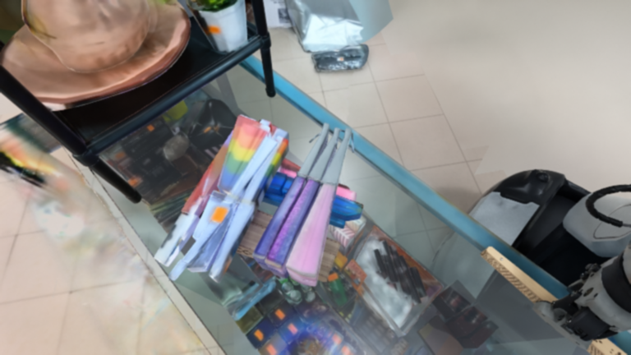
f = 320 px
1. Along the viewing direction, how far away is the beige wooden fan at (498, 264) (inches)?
17.2 in
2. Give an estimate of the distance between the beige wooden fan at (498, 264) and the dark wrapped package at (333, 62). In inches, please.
66.9 in
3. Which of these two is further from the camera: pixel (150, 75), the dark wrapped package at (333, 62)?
the dark wrapped package at (333, 62)
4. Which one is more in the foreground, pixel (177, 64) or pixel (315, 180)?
pixel (315, 180)
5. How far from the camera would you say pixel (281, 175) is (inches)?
18.8 in
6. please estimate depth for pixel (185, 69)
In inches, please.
19.2 in
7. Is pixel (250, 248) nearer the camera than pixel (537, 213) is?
yes
